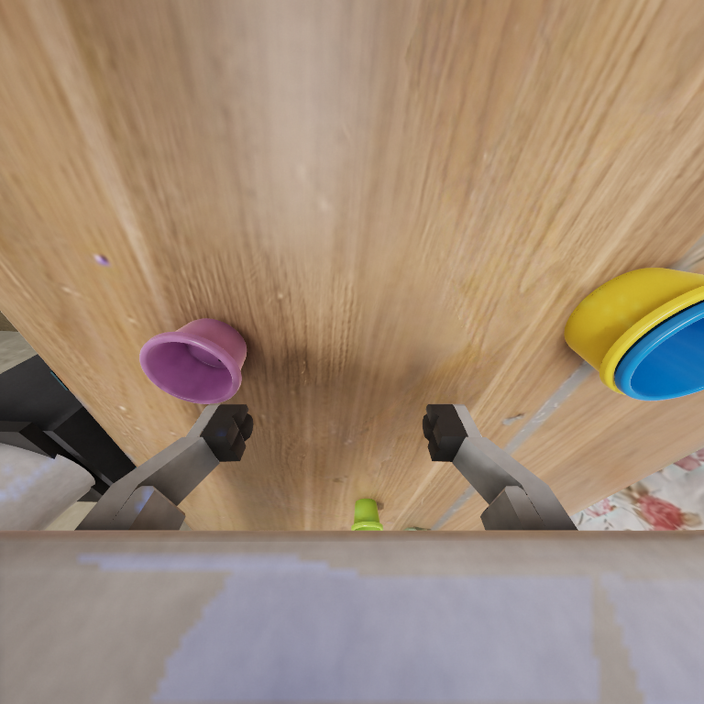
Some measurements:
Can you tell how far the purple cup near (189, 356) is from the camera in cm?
roughly 17.3 cm

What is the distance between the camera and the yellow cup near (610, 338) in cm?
roughly 13.7 cm

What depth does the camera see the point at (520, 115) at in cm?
roughly 10.3 cm

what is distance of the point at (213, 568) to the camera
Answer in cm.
roughly 4.5 cm

